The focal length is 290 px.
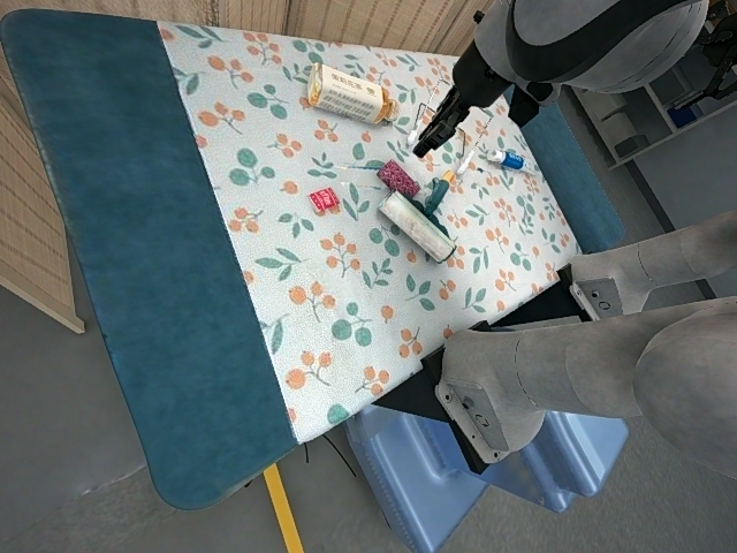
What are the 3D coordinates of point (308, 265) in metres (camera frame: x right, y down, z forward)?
(-0.098, -0.018, 0.463)

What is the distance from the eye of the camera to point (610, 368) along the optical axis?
310mm

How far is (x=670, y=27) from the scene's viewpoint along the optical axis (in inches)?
8.59

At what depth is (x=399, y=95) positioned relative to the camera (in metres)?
0.68

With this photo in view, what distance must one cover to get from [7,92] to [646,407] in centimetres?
130.8

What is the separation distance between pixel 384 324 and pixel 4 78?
1043mm

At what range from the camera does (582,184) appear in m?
0.96

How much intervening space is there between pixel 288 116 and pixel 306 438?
538 millimetres

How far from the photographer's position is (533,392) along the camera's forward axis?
0.37m

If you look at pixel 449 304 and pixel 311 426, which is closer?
pixel 311 426

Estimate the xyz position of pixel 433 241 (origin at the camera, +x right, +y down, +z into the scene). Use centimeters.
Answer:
(12.2, -6.6, 53.7)

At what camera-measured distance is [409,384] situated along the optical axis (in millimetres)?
590

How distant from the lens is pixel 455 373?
0.46 m

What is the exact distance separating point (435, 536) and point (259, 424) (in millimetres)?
838

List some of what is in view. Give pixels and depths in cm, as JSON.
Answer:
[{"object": "amber drink bottle", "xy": [351, 93], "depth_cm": 54.3}, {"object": "pink patterned playing card", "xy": [395, 176], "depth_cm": 58.9}, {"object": "small red candy packet", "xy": [318, 199], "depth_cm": 49.7}]

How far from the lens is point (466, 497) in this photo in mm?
937

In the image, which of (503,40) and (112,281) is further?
(112,281)

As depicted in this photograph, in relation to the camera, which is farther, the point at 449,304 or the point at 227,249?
the point at 449,304
